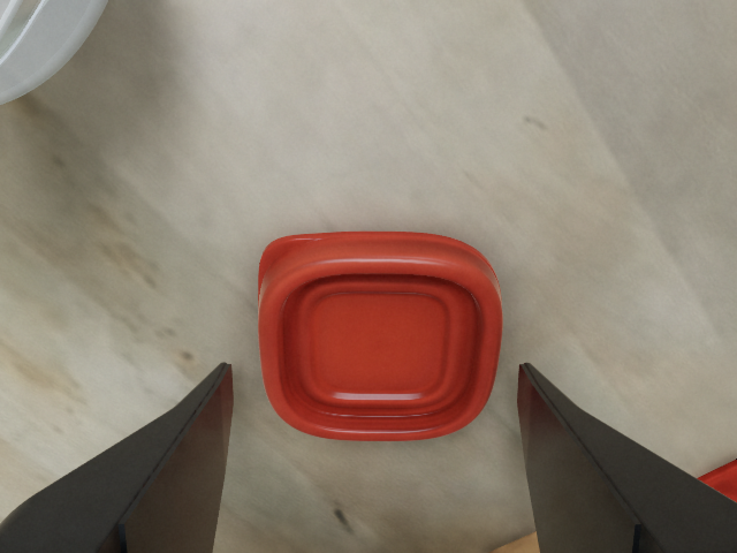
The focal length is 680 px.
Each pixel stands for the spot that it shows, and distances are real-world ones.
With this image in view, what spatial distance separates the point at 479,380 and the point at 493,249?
0.038 m

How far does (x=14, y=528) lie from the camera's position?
0.346 ft

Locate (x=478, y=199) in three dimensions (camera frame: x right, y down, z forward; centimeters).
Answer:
(2.8, -1.9, 17.0)

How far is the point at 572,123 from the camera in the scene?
0.522ft

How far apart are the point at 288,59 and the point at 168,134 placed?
3.4 centimetres

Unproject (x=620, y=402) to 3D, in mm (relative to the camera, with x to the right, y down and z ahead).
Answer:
(78, 39, 210)

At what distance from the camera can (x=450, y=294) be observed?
17.8cm

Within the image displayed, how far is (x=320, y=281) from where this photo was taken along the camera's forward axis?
0.176 metres

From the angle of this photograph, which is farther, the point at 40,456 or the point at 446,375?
the point at 40,456

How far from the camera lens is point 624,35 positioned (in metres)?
0.148

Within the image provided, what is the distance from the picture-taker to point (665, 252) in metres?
0.179

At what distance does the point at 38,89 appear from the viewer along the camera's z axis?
154 mm

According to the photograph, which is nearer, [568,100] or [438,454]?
[568,100]

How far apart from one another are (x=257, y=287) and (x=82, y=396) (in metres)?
0.071

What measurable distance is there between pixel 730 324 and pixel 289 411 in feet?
0.421

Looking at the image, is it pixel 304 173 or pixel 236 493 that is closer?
pixel 304 173

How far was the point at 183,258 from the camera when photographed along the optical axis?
0.180 meters
